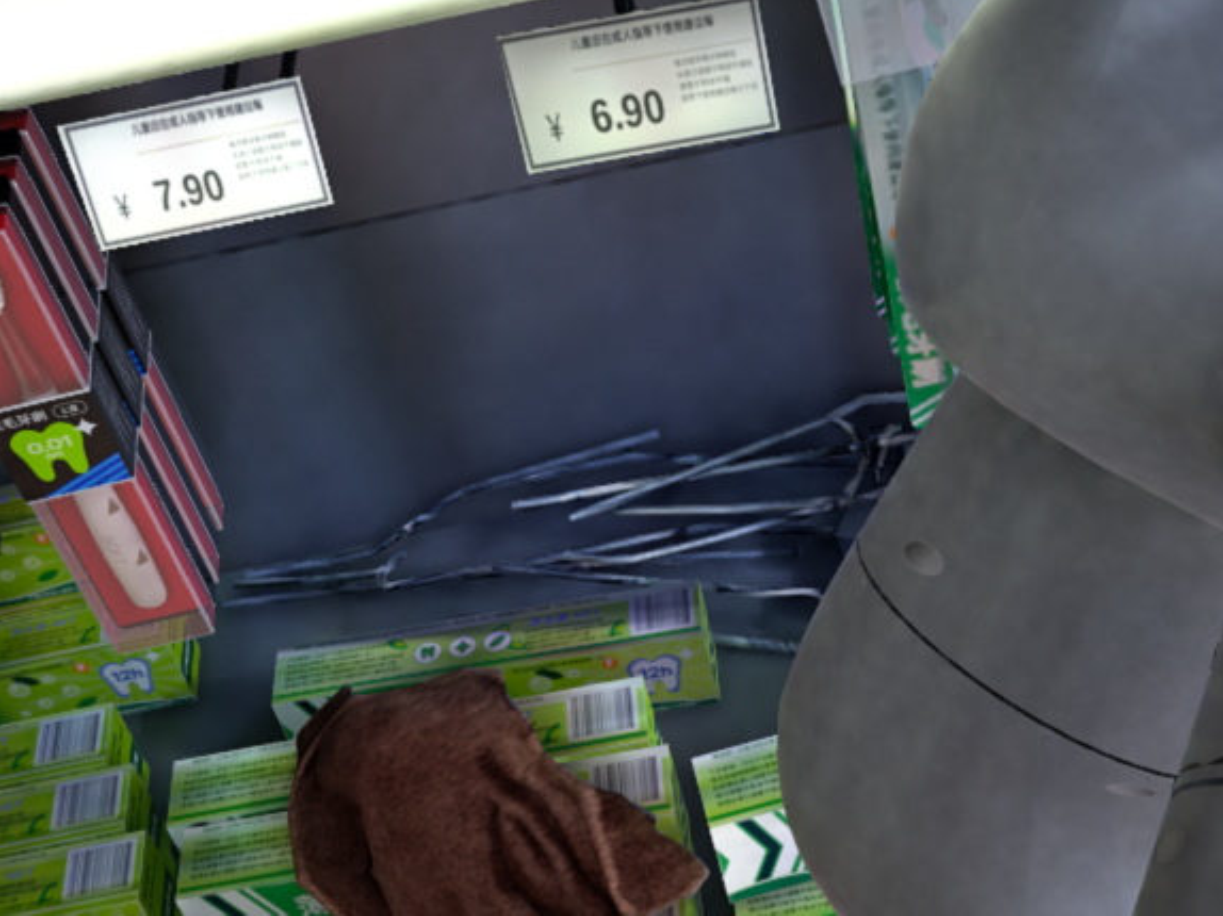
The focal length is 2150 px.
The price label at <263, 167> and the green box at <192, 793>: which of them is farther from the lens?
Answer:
the green box
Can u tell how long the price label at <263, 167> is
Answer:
approx. 6.5cm
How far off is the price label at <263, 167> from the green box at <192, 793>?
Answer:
approx. 33.6cm
